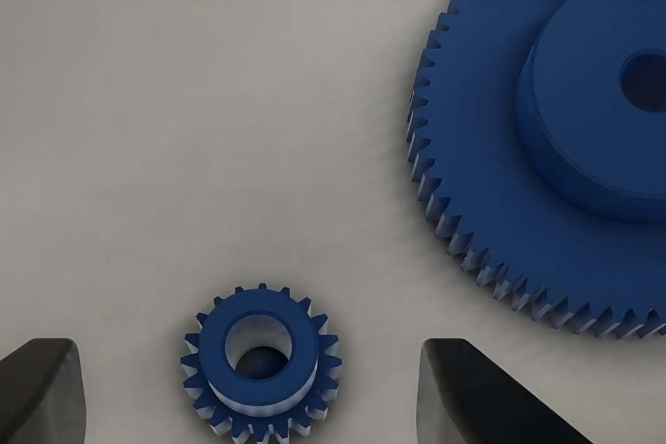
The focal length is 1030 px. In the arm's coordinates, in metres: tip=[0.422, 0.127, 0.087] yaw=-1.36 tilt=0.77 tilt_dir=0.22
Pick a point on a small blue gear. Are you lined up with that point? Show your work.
Small blue gear: pixel (308, 341)
Going straight down, the gripper lands at: (263, 432)
Error right in the picture ~ 0.006 m
Error up in the picture ~ 0.011 m
Picture right, in the arm's axes = (cos(yaw), sin(yaw)) = (cos(-1.36), sin(-1.36)) = (0.209, -0.978)
Picture up, in the arm's axes = (-sin(yaw), cos(yaw)) = (0.978, 0.209)
Move = error right * picture right + error up * picture up = 0.006 * (0.209, -0.978) + 0.011 * (0.978, 0.209) = (0.012, -0.004) m
Goal = tip + move = (0.422, 0.127) + (0.012, -0.004) = (0.434, 0.123) m
Length of the move = sqrt(0.012**2 + (-0.004)**2) = 0.013 m
Lined up (within 0.02 m)? 0.013 < 0.02, so yes
